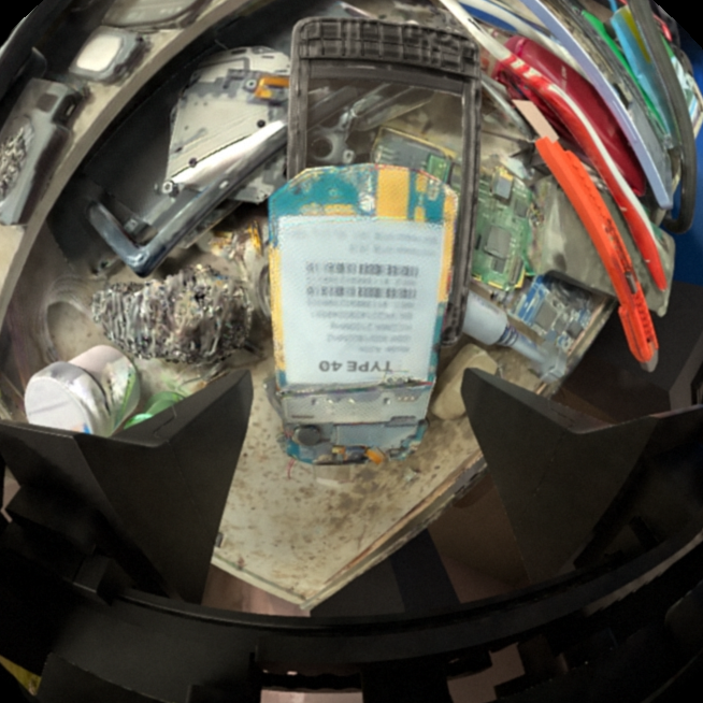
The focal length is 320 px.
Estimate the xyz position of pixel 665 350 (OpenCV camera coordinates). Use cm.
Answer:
(30.4, -0.3, 20.9)

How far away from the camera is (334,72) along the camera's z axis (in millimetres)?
79

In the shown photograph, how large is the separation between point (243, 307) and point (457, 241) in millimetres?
79

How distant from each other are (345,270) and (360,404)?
0.050 metres

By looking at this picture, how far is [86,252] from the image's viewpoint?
98 millimetres

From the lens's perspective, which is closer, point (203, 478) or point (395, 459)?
point (203, 478)

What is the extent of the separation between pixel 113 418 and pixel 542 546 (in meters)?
0.146

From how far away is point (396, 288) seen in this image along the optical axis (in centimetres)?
10.5

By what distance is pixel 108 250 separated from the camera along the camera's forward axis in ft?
0.328

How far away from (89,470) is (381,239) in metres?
0.095

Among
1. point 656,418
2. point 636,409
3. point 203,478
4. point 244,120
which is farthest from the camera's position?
point 636,409

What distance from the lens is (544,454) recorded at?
0.215 feet

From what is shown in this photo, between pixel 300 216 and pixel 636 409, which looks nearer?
pixel 300 216

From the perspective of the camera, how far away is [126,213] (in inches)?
3.82

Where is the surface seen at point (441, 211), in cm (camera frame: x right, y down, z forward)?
(2.9, -4.5, 9.5)

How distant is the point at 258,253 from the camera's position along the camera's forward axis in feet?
0.380

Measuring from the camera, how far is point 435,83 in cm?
8.2
